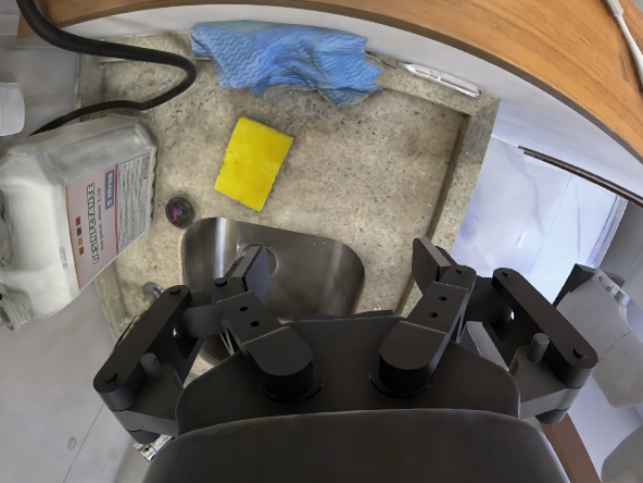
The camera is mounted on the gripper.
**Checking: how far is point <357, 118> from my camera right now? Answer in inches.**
13.6 in

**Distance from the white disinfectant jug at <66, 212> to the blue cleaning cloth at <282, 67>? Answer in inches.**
10.9 in

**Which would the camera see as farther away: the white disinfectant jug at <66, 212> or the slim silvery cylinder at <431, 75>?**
The slim silvery cylinder

